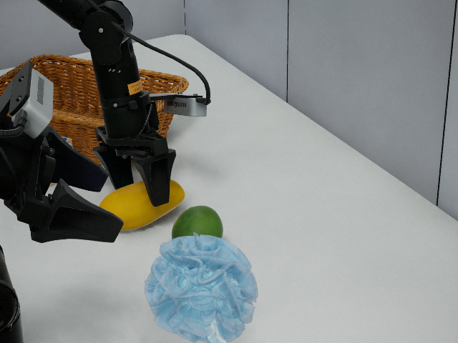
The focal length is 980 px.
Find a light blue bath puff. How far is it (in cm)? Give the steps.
Pixel: (210, 276)
Opposite edges: (151, 266), (253, 310)
Size in pixels = √((253 − 151)² + (310 − 266)²) = 111 px
Actual size ≈ 12.4 cm
Depth = focal length × actual size / size in pixels = 980 × 12.4 / 111 = 109.5 cm
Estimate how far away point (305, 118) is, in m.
1.614
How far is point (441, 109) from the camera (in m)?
1.297
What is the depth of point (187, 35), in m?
1.991
